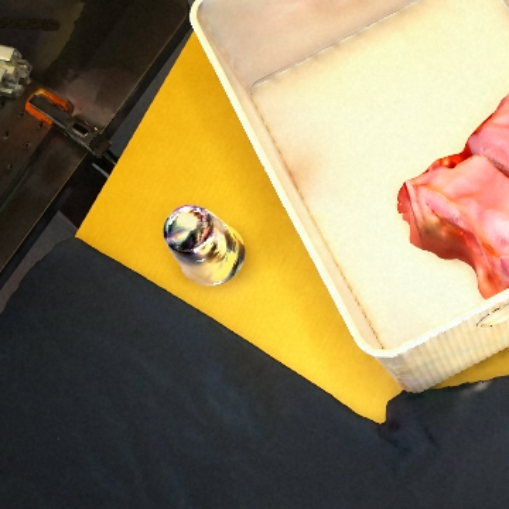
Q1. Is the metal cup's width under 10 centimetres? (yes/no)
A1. Yes

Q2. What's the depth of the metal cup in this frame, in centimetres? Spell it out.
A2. One hundred eighteen centimetres

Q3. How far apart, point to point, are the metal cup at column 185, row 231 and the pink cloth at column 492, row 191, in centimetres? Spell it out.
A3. Twenty-eight centimetres

